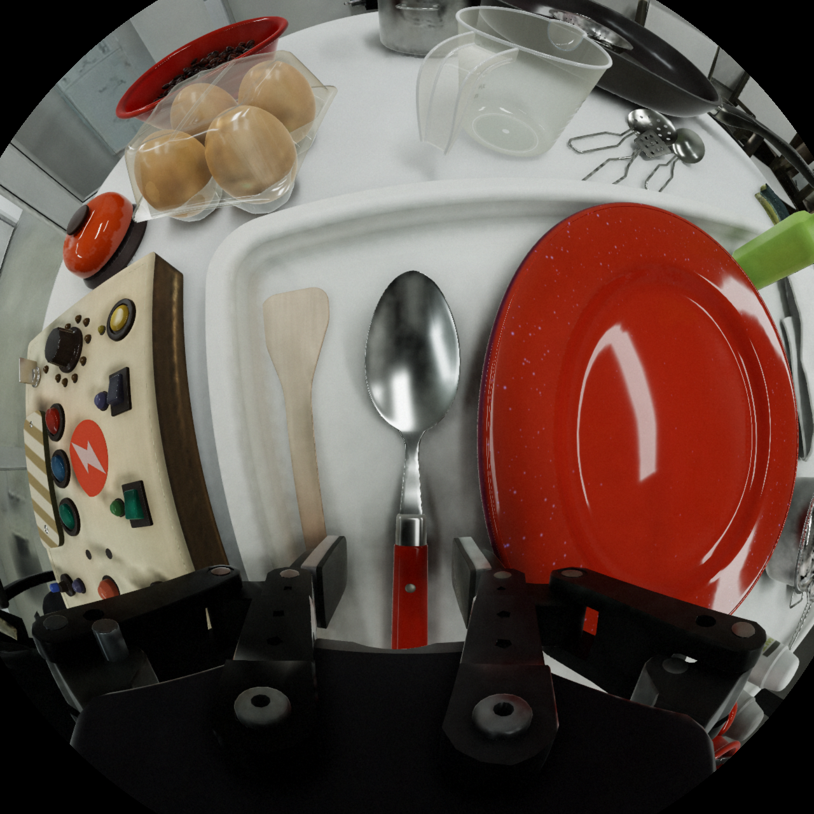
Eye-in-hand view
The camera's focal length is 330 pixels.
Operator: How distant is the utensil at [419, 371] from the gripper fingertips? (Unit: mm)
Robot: 76 mm.
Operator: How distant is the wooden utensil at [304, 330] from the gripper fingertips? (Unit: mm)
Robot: 105 mm.
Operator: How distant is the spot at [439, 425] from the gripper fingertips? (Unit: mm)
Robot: 57 mm.
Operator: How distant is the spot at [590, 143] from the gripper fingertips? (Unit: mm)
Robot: 295 mm.
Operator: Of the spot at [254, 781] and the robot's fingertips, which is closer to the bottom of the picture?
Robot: The spot at [254, 781].
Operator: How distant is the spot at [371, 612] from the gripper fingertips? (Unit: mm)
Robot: 38 mm.
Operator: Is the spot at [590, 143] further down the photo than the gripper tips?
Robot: No.
